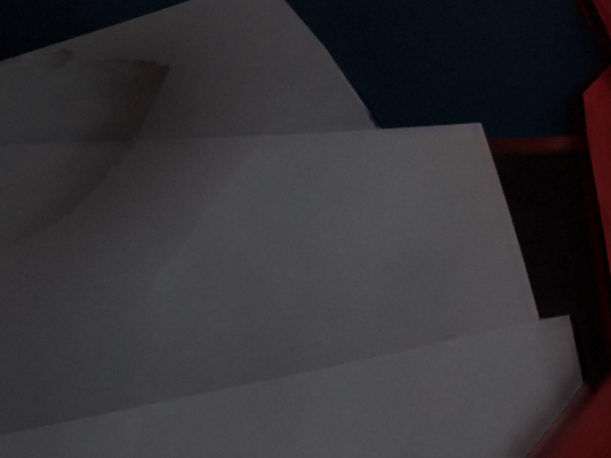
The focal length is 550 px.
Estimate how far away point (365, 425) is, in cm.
10.8
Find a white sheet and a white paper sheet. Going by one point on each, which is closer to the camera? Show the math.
White sheet: at (70, 331), depth ≈ 10.6 cm
White paper sheet: at (197, 67), depth ≈ 13.4 cm
Comparison: 10.6 < 13.4
Closer to the camera: white sheet
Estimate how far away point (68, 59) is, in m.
0.129
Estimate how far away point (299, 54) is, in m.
0.140
